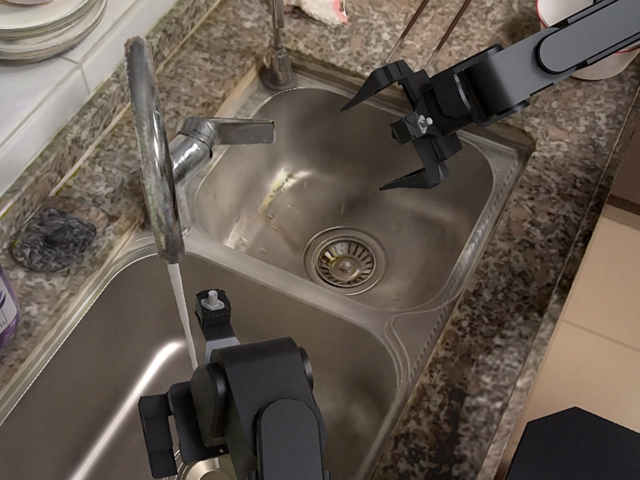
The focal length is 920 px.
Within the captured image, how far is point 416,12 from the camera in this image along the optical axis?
125.6 cm

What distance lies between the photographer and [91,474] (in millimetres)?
1091

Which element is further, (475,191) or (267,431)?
(475,191)

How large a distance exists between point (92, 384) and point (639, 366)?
3.844ft

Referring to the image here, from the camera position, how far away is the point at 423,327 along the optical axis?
1.001 m

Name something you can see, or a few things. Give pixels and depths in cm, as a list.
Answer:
- sink strainer (347,258): 128.4 cm
- chrome mixer tap (181,162): 101.8 cm
- slim metal faucet (280,63): 120.2 cm

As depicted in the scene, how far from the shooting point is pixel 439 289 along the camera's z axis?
1.211m

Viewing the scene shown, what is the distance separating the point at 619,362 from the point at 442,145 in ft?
3.289

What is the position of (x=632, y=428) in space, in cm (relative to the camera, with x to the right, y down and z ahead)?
(59.5, 36.0, 175.1)

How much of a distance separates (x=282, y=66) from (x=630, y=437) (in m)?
0.818

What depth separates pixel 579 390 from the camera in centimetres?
179.9

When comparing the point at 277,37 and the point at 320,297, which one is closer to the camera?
the point at 320,297

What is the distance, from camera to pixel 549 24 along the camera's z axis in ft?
3.952

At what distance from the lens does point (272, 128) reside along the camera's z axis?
1061 millimetres

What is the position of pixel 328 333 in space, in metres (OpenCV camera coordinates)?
(0.010, 0.108, 1.060)

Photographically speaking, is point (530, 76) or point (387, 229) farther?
point (387, 229)

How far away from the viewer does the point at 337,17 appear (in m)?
1.252

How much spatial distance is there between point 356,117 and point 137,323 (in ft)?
1.298
